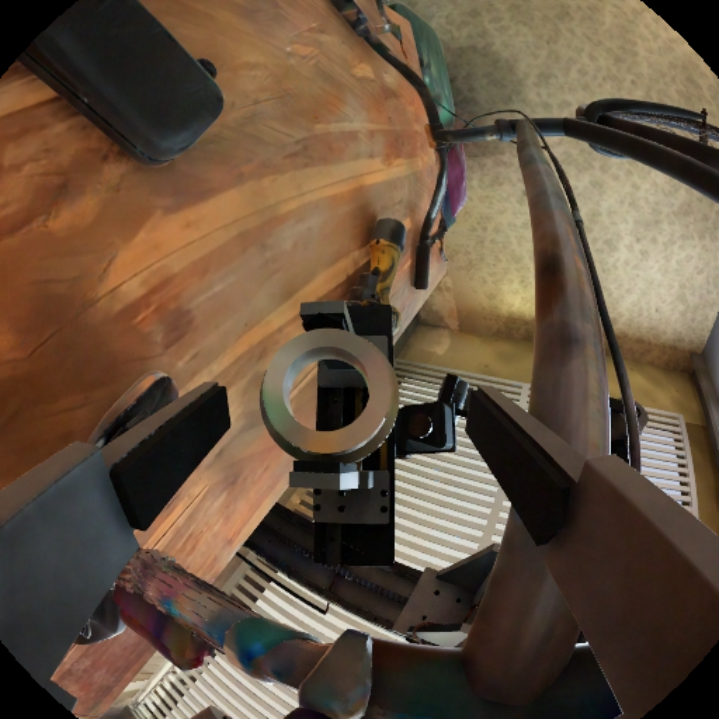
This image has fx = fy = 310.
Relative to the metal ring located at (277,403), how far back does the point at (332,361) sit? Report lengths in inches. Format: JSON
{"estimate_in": 1.6}
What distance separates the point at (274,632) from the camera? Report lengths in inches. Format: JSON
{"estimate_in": 2.8}
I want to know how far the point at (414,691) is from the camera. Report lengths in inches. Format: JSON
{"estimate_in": 1.8}
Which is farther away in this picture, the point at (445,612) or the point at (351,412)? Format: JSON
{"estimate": "point at (445,612)"}
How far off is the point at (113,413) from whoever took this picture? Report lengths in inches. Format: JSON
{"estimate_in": 6.4}
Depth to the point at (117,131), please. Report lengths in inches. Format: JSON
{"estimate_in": 5.0}
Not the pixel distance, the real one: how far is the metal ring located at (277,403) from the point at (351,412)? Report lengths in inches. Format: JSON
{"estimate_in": 3.8}
